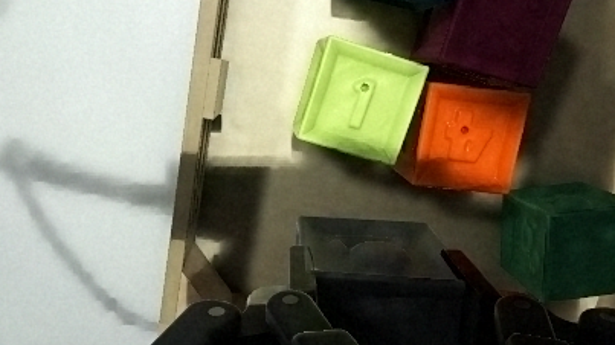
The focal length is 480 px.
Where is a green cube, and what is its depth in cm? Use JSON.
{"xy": [591, 258], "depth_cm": 27.0}
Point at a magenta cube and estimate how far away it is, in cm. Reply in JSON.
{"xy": [518, 9], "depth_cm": 23.6}
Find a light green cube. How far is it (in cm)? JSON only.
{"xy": [351, 113], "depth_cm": 24.5}
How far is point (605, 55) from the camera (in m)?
0.294
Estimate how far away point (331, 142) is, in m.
0.245
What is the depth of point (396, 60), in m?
0.236
